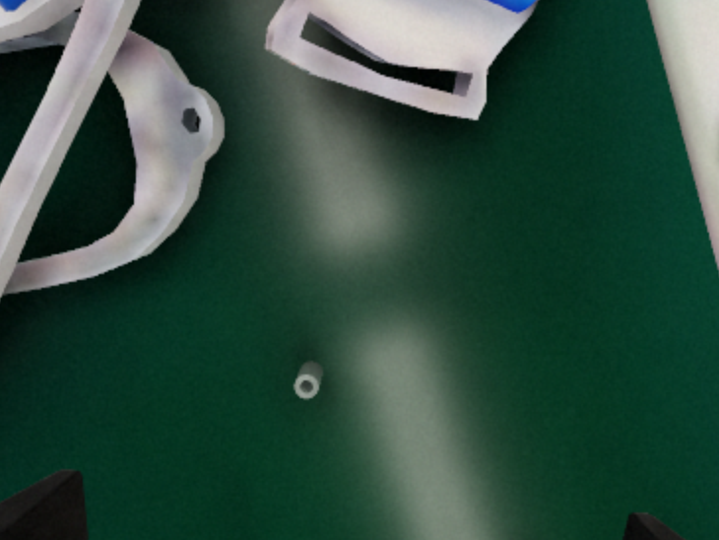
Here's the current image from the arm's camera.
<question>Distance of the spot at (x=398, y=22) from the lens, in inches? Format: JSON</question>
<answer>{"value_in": 5}</answer>
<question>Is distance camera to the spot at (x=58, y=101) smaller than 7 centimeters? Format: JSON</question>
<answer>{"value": false}</answer>
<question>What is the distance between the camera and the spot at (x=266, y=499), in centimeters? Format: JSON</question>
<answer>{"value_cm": 17}</answer>
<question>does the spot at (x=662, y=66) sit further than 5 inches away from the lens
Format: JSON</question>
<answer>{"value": true}</answer>
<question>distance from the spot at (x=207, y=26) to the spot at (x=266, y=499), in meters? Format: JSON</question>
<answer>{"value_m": 0.10}</answer>
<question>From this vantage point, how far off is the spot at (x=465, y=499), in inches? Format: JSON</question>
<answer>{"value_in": 7}</answer>
